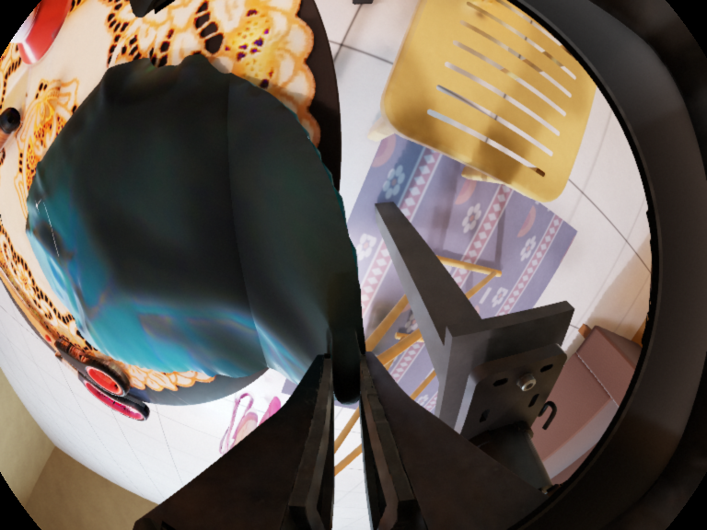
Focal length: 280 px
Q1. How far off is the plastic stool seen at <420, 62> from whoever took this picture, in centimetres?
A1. 29 centimetres

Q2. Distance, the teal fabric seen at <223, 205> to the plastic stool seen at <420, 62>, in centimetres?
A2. 33 centimetres

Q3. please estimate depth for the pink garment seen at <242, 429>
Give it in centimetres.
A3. 37 centimetres

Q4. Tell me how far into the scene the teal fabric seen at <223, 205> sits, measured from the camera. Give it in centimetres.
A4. 12 centimetres

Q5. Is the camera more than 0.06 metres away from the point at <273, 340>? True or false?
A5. true

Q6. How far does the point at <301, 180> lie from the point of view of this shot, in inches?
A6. 4 inches

